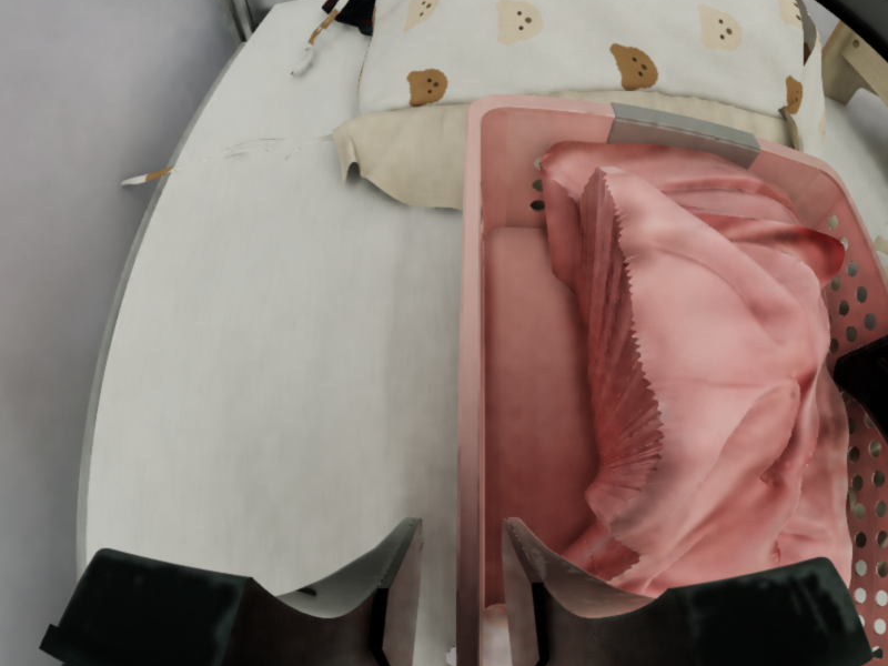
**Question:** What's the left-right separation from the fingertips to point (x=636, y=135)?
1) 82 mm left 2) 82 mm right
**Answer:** 2

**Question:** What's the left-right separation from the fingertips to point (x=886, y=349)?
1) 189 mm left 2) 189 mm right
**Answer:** 2

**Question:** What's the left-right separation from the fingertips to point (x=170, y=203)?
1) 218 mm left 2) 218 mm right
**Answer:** 1

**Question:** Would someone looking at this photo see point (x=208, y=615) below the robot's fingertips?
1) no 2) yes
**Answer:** 2

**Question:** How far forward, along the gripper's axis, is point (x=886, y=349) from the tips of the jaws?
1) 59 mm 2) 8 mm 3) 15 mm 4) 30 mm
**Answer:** 4

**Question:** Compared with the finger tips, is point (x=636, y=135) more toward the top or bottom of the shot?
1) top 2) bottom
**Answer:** 1

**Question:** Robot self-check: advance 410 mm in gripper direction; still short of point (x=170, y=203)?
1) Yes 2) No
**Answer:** 2

